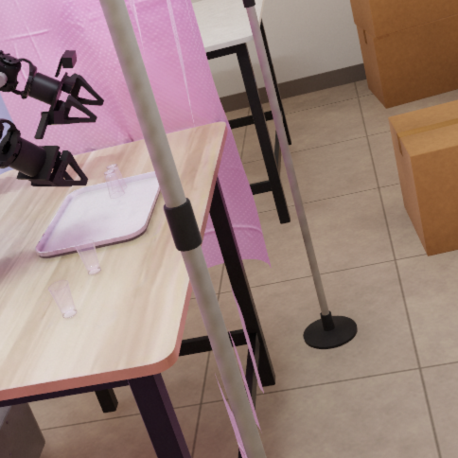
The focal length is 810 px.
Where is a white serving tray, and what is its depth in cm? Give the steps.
Position in the image: (95, 209)
Edges: (47, 227), (156, 203)
Apparent size = sqrt((156 - 47)^2 + (227 - 203)^2) = 112 px
Actual size ≈ 23.1 cm
Depth = focal length * actual size / apparent size = 810 * 23.1 / 112 = 167.1 cm
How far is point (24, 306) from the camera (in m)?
1.37
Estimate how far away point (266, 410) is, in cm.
214.9
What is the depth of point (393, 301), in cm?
244.8
